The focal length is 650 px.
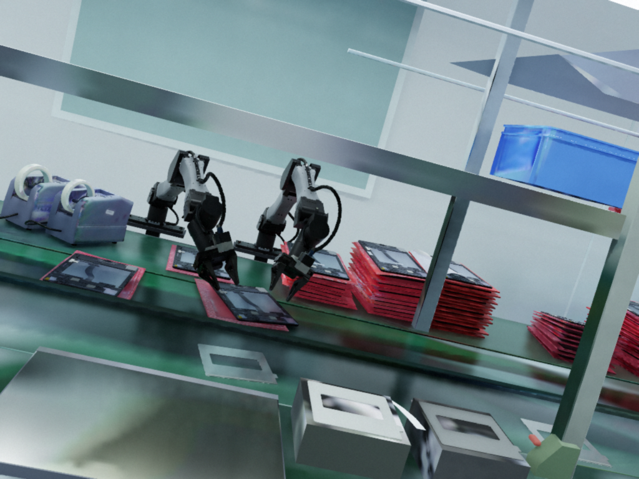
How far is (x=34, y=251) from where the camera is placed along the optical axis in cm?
163.8

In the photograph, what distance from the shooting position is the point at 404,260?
2.017 meters

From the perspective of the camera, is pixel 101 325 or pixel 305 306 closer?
pixel 101 325

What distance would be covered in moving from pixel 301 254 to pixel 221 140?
4.642 ft

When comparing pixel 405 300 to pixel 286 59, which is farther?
pixel 286 59

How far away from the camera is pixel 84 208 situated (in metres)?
1.741

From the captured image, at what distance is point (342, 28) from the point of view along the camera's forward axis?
2.890 meters

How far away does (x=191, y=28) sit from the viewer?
9.267ft

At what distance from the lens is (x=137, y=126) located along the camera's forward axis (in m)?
2.888

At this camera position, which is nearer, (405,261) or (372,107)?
(405,261)

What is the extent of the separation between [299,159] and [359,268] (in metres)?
0.387

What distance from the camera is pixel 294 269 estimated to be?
1711 millimetres

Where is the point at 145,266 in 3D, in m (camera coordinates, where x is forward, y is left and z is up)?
(1.760, 0.471, -0.072)

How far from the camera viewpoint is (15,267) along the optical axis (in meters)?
1.491

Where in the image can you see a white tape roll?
(73, 183)

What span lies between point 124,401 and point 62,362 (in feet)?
0.467

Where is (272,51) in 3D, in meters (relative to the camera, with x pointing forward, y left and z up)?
(2.880, 0.208, 0.831)

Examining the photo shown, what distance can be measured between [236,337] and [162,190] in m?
0.855
